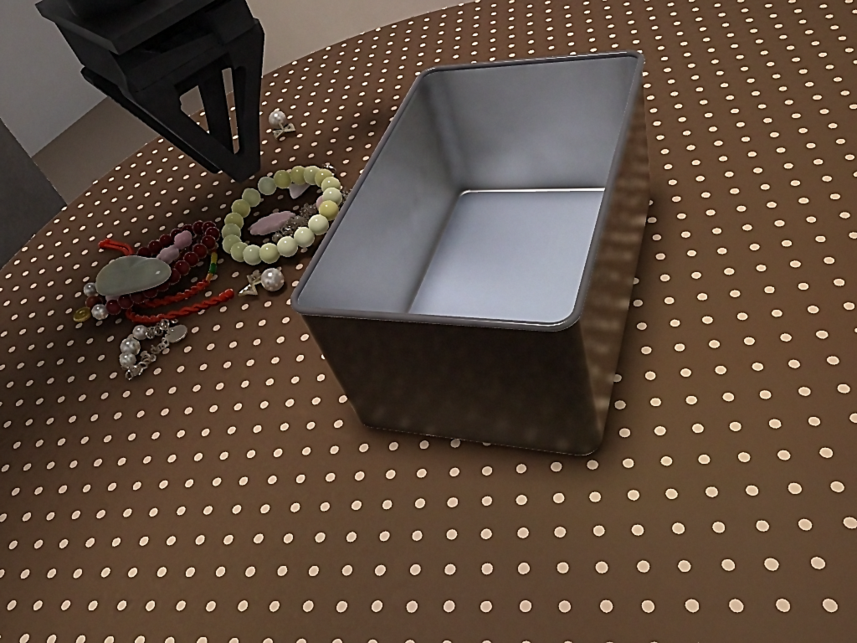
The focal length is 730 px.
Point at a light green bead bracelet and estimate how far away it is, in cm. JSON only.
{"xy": [316, 223], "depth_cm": 36.5}
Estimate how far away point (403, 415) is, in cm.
27.1
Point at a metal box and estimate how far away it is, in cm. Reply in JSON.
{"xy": [500, 266], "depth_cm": 33.0}
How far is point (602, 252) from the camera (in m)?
0.24
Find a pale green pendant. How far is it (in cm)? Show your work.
Position in the image: (129, 277)
Edge pixels: (96, 280), (169, 266)
Apparent size = sqrt((169 - 96)^2 + (280 - 266)^2) = 74 px
Real size: about 3.9 cm
Distance = focal length * real size / apparent size = 730 * 3.9 / 74 = 38.5 cm
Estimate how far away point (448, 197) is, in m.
0.36
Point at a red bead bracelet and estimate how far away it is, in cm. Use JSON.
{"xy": [184, 239], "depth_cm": 38.8}
